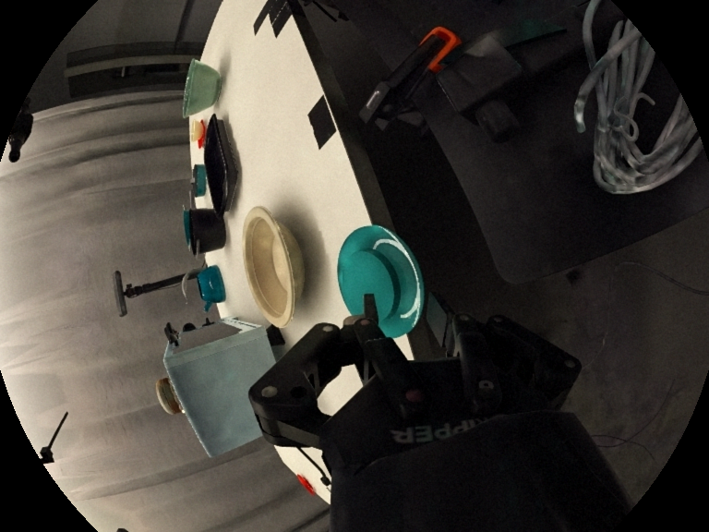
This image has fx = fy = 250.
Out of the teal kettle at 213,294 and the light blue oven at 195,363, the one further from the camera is the teal kettle.
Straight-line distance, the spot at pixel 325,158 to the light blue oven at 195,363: 32.7 centimeters.
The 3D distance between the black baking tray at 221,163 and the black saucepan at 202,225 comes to 15.3 centimeters.
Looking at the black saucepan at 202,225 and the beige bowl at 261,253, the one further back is the black saucepan.
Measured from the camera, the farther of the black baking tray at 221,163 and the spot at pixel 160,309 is the spot at pixel 160,309.
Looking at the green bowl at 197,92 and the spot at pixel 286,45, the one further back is the green bowl at 197,92.
